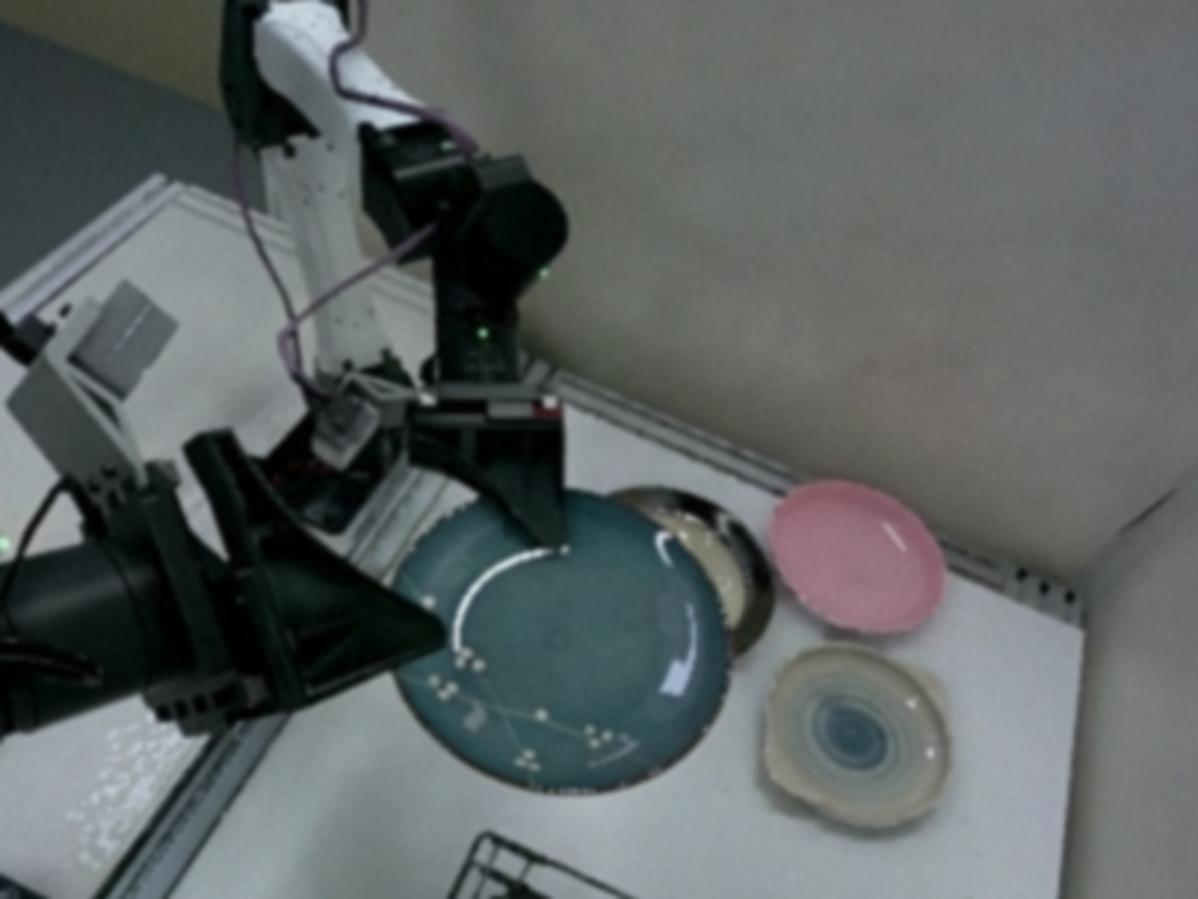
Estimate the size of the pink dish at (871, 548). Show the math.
Physical size ≈ 19.8 cm
Edge pixels: (772, 516), (940, 600)
Size in the image = √((940 - 772)² + (600 - 516)²) = 188 px
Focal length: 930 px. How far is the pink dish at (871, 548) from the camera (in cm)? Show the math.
Distance from the camera = focal length · physical size / size in the image = 930 · 19.8 / 188 = 97.9 cm
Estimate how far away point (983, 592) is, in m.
1.051
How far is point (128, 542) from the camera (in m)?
0.322
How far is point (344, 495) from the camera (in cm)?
97.0
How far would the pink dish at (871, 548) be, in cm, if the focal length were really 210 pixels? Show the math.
Distance from the camera = focal length · physical size / size in the image = 210 · 19.8 / 188 = 22.1 cm
